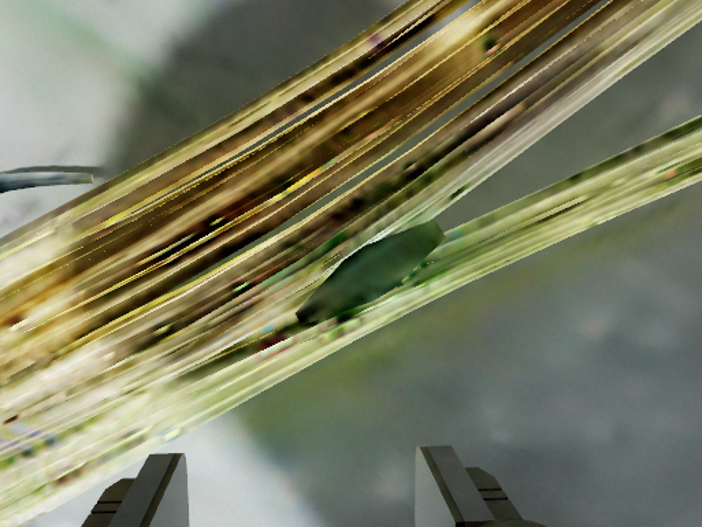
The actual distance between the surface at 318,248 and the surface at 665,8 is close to 11.1 cm.
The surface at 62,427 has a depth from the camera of 22.2 cm.
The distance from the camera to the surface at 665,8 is 19.5 cm.
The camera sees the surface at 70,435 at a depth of 22.2 cm.
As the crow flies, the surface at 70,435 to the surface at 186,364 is 4.4 cm.
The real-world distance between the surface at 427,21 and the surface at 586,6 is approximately 4.0 cm.
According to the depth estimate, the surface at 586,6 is 18.9 cm from the camera.
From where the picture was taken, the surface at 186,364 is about 21.6 cm away.
